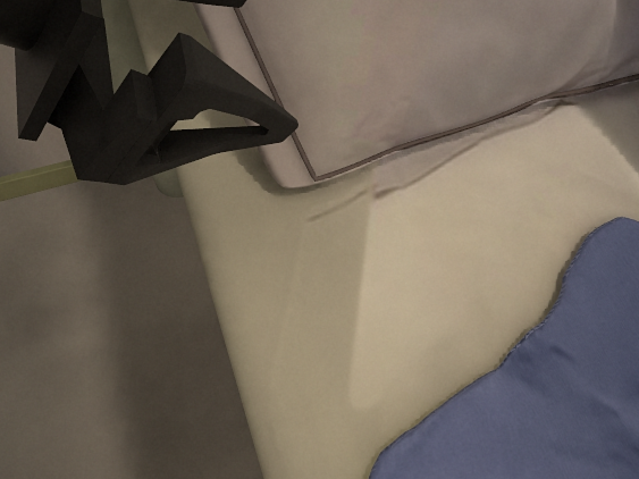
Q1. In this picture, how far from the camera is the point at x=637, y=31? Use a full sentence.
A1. The z-distance from the camera to the point at x=637, y=31 is 38.3 cm.

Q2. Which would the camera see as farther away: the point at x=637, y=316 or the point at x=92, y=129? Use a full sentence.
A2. Looking at the point at x=637, y=316 and the point at x=92, y=129, the one further back is the point at x=637, y=316.

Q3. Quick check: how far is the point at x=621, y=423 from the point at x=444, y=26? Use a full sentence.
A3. The 3D distance between the point at x=621, y=423 and the point at x=444, y=26 comes to 28.3 cm.

